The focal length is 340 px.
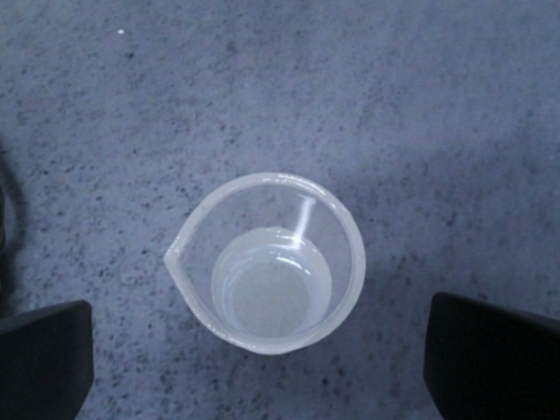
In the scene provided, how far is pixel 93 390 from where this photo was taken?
0.414 ft

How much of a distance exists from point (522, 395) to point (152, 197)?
153 millimetres

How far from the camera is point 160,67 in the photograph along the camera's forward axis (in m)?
0.202

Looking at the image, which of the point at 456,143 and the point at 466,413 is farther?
the point at 456,143

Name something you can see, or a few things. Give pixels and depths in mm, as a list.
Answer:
- clear beaker [244, 280]: 122 mm

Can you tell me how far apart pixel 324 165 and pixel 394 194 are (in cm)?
3.7

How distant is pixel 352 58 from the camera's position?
0.208m

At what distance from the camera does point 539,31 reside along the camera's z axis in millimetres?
222

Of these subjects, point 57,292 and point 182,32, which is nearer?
point 57,292

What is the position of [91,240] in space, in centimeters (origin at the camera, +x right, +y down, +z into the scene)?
(-8.7, 1.4, 15.3)

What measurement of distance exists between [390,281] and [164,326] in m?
0.097

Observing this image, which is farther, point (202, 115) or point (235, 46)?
point (235, 46)

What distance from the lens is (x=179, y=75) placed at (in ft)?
0.653

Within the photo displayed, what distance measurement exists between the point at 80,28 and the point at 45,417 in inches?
9.30

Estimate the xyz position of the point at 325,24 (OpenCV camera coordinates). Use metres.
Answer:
(0.028, -0.116, 0.221)

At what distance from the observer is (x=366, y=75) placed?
7.96 inches

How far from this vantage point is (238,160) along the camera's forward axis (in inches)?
6.87

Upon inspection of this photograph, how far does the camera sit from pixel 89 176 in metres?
0.168
